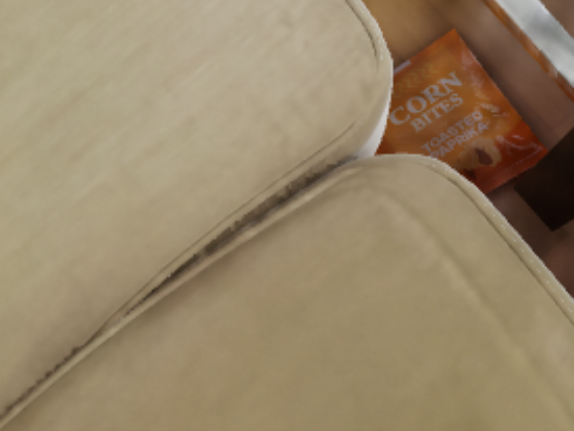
For point x=523, y=123 versus point x=188, y=53, the deeper object is point x=523, y=123.
From the viewpoint of this photo, point x=165, y=184 is 0.54 meters away.
By my estimate, point x=184, y=194 is 0.54 meters from the camera.
The distance from the camera to point x=225, y=369 is 0.52 meters.
The distance from the camera to point x=394, y=165 comes out to 0.54 meters.
From where the picture was taken, point x=269, y=415 is about 0.52 meters away.
